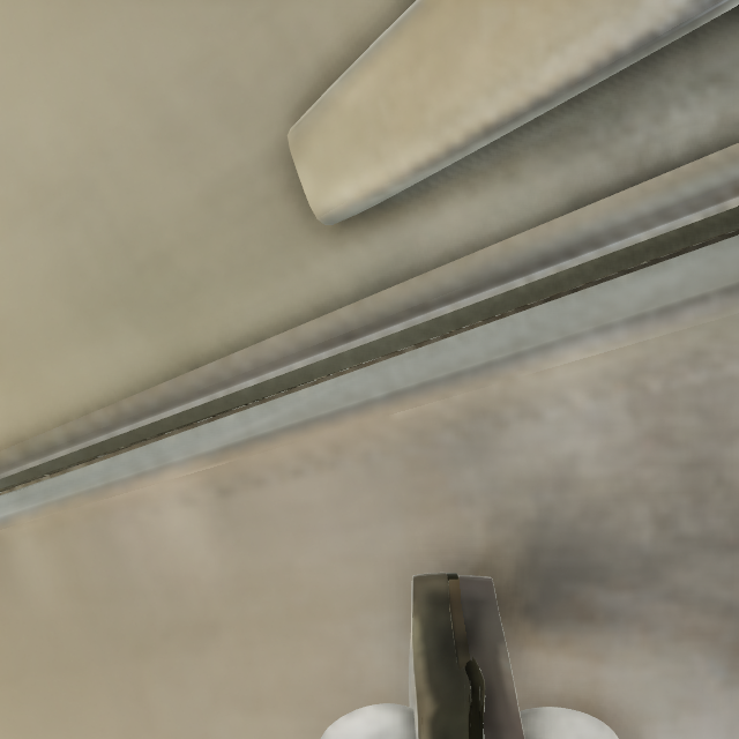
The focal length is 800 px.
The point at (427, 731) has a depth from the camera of 95 millimeters.
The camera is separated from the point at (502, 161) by 159 millimeters.
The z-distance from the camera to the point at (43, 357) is 273 millimeters.
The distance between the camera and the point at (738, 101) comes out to 133 millimeters.
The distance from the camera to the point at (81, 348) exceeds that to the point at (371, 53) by 104 millimeters.
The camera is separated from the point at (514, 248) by 157 millimeters.
